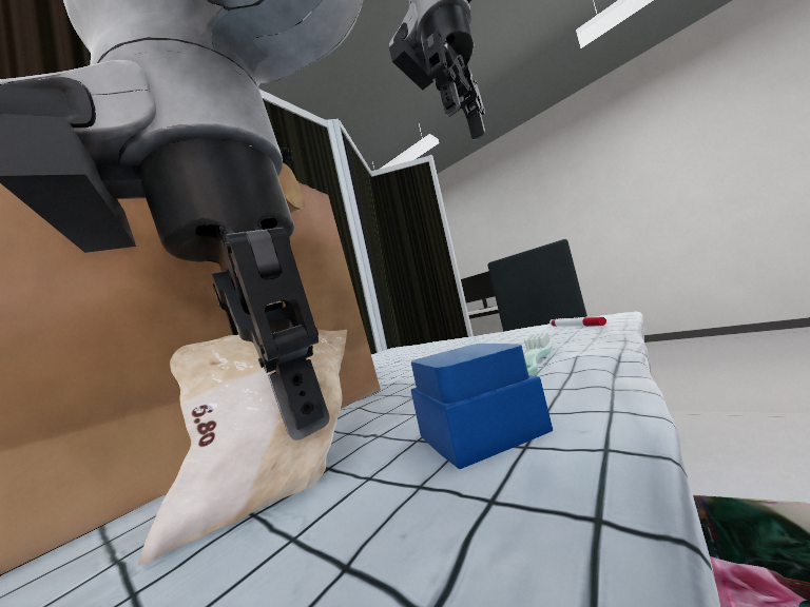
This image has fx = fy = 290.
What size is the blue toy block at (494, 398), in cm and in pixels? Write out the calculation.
True size ≈ 8.4 cm
Opposite edges: (416, 419), (542, 386)
Size in the image = √((542 - 416)² + (419 - 386)²) = 130 px
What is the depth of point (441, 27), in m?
0.425
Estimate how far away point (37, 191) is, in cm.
12.3
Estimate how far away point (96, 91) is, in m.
0.137
